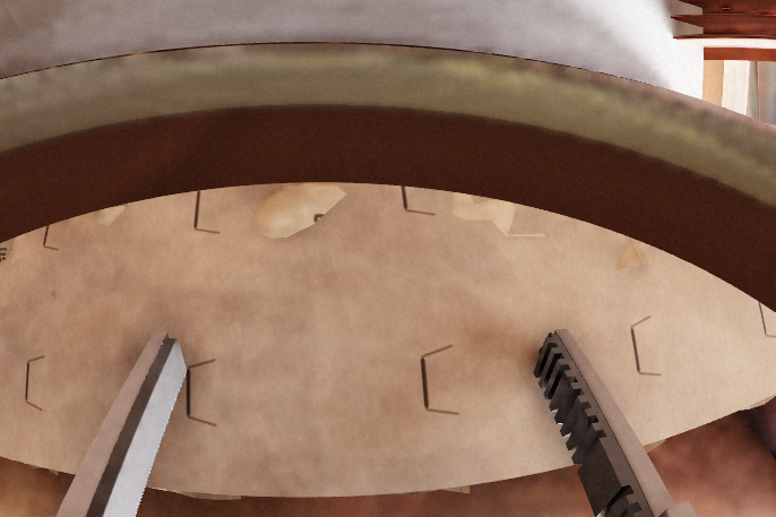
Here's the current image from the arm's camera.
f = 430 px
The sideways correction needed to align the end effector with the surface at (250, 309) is 3.1 cm to the left.
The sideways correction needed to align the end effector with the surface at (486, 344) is 3.3 cm to the right.
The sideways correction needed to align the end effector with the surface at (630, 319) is 8.0 cm to the right.
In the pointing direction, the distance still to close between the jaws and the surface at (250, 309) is 2.0 cm.
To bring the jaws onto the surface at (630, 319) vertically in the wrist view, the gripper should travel 0.2 cm up.
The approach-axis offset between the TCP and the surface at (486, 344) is 0.8 cm.
